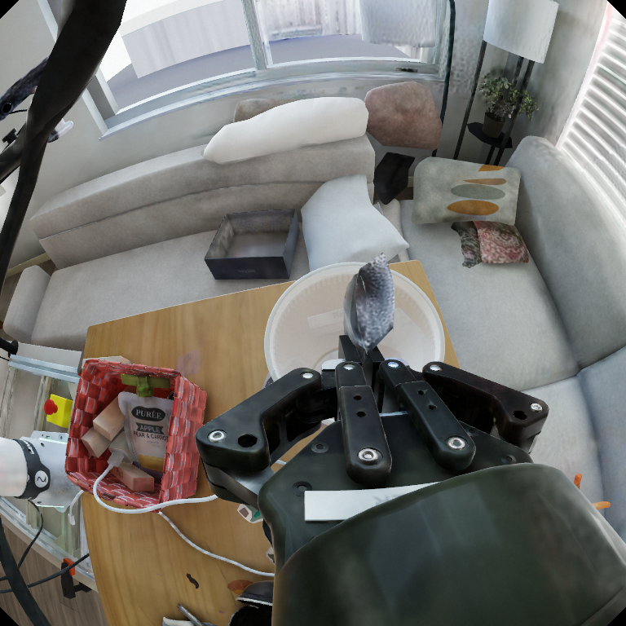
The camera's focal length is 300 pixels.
Q1. Which is further off, the shoe box at (x=247, y=249) or the block at (x=104, y=426)?
Options: the block | the shoe box
A1. the shoe box

Q2. farther from camera: the white charging cable at (x=138, y=511) or the cushion at (x=491, y=196)?
Options: the white charging cable | the cushion
A2. the cushion

Q3. Is the camera closer to point (x=240, y=125) than to point (x=271, y=390)?
Options: No | Yes
A3. No

Q4. Are the camera and point (x=390, y=307) separated by more than 7 centimetres?
Options: No | Yes
A4. Yes

